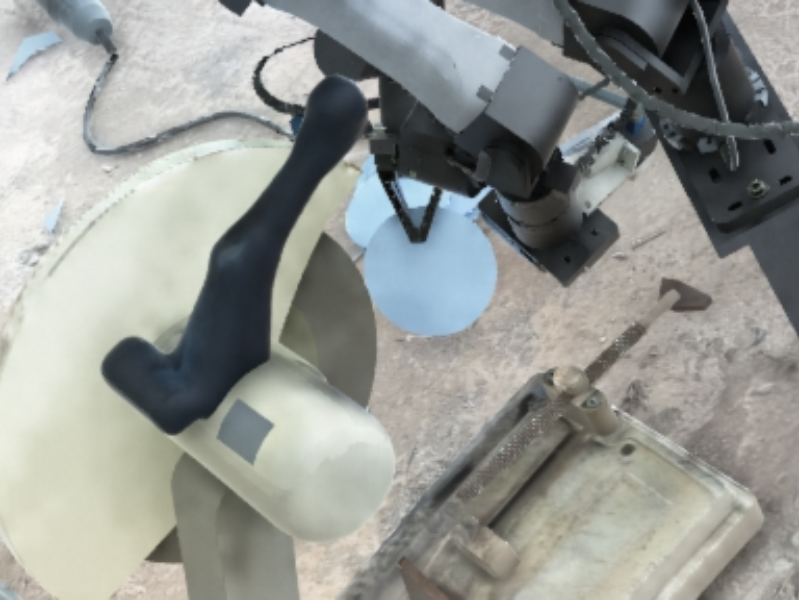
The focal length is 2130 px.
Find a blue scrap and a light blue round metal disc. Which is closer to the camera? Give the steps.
Blue scrap: pixel (38, 42), depth ≈ 258.2 cm
Light blue round metal disc: pixel (444, 278), depth ≈ 186.9 cm
Depths: 186.9 < 258.2
Answer: light blue round metal disc
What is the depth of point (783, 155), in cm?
138.7
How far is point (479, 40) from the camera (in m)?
1.529
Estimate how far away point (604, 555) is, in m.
1.607
